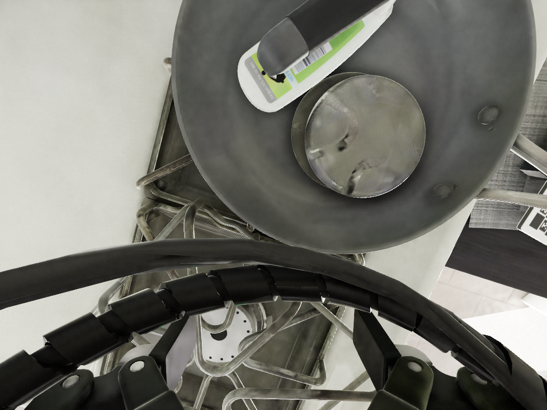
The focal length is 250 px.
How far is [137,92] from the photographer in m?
0.225

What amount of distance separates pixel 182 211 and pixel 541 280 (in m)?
0.577

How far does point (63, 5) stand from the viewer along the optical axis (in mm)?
214

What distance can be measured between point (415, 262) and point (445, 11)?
0.197m

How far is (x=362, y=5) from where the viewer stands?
117 millimetres

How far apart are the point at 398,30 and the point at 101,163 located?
271mm

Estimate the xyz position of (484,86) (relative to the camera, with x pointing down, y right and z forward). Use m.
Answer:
(-0.077, 0.138, 0.164)

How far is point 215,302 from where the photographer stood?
69mm

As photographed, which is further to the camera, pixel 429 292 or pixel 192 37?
pixel 429 292

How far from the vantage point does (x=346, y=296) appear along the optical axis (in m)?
0.076

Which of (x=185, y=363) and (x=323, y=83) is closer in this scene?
(x=185, y=363)

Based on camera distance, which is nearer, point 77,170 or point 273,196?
point 273,196

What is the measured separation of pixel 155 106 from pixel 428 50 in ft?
0.732

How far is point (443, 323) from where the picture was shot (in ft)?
0.236

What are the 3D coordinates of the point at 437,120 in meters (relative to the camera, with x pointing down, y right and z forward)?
(-0.062, 0.120, 0.184)

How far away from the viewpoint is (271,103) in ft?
0.518

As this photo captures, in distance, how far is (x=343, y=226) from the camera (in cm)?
18.1

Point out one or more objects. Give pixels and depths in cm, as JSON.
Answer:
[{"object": "grate", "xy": [332, 397], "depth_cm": 18.8}]
